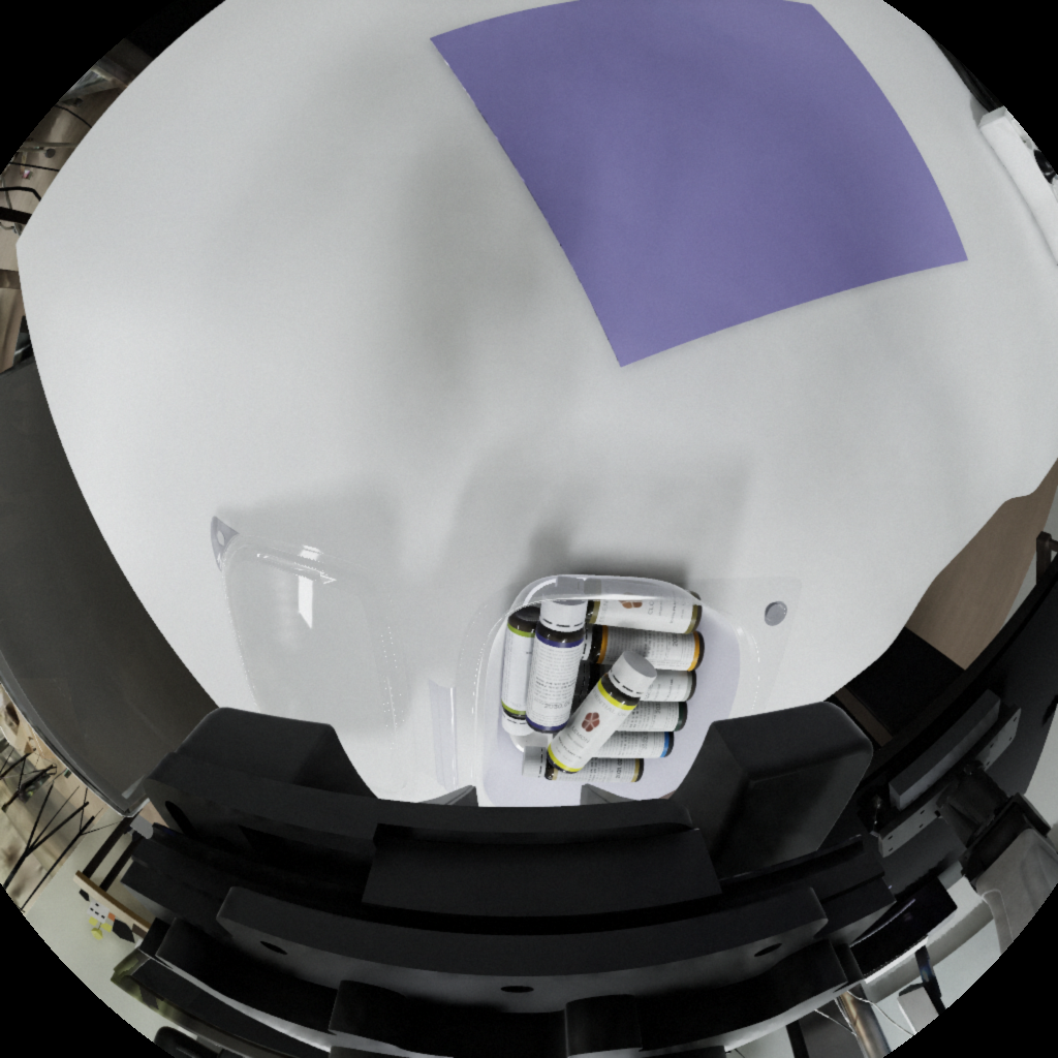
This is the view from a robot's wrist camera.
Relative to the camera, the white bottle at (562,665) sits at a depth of 20.0 cm.
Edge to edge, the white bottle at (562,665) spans 2.3 cm.
